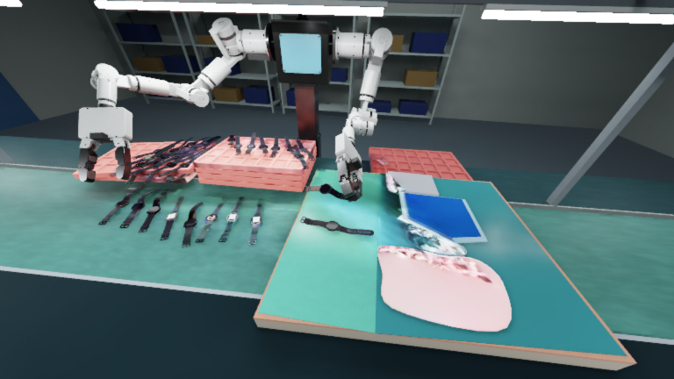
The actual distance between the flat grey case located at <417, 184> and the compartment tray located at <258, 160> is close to 72 cm.
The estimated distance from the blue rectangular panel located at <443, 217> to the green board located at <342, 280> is 44 cm.
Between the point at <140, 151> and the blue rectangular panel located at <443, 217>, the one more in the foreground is the blue rectangular panel located at <443, 217>.
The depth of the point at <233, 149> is 105 cm.
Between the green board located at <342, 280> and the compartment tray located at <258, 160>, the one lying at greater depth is the compartment tray.
